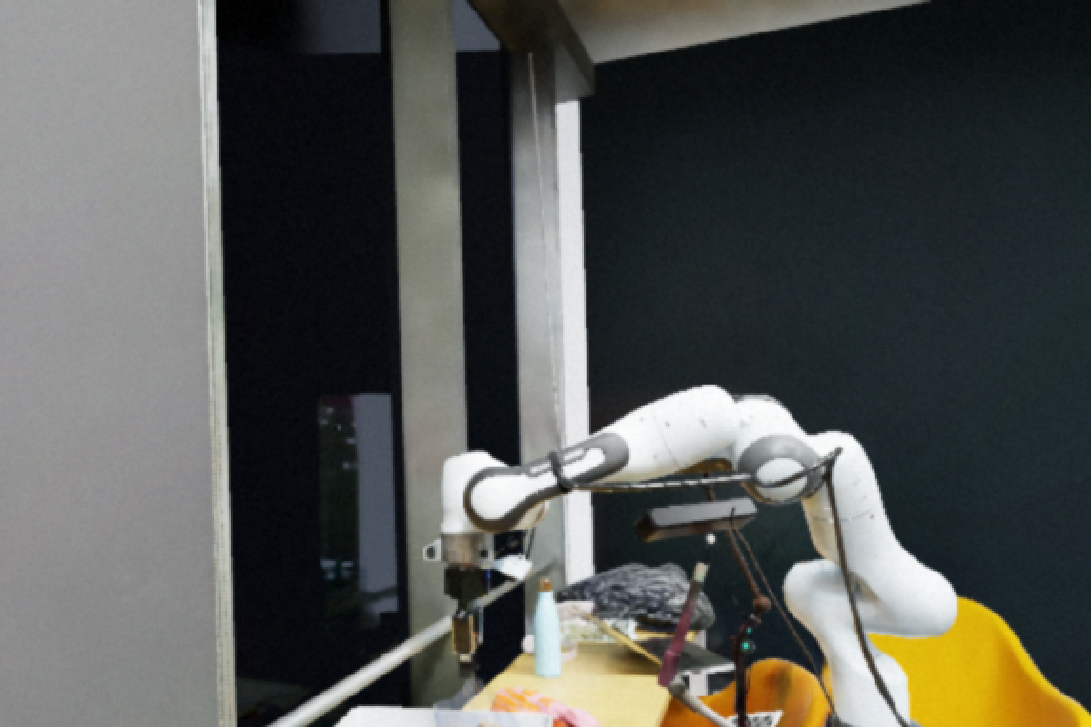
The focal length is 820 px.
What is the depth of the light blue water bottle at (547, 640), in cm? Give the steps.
Actual span ≈ 22.9 cm
Endpoints: (547, 591), (547, 678)
Apparent span = 678 - 591 = 87 px
Distance = focal length * actual span / apparent span = 820 * 22.9 / 87 = 215.8 cm
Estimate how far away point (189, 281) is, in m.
1.186
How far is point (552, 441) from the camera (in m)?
3.119
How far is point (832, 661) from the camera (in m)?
1.319
